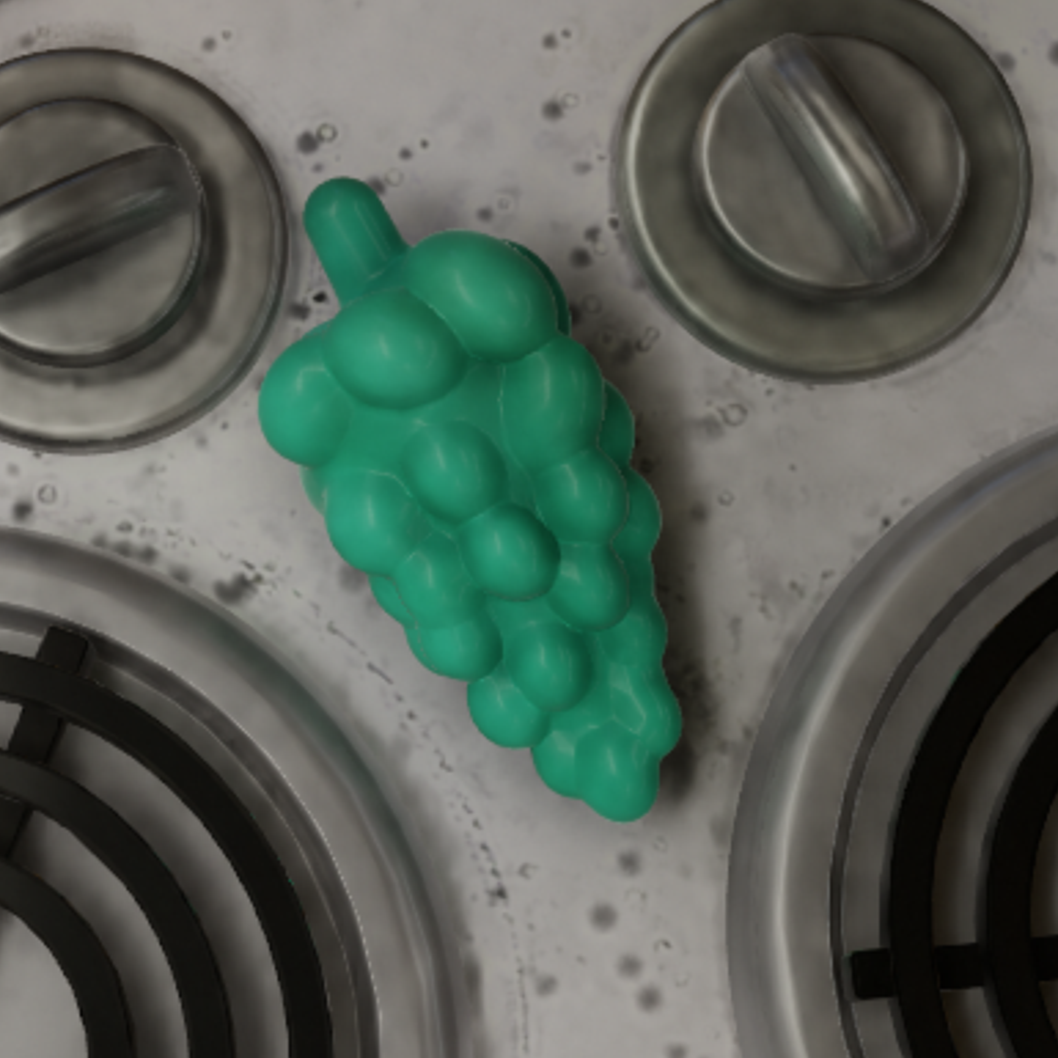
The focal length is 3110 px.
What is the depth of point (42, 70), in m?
0.401
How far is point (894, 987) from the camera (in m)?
0.360
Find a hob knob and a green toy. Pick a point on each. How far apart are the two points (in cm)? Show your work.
Hob knob: at (92, 223), depth ≈ 38.1 cm
Green toy: at (449, 397), depth ≈ 36.1 cm
Difference in the image plane ≈ 4.8 cm
Depth difference = 38.1 - 36.1 = 2.0 cm
Total distance = √(difference in the image plane² + depth difference²) = √(4.8² + 2.0²) = 5.2 cm
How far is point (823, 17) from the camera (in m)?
0.400
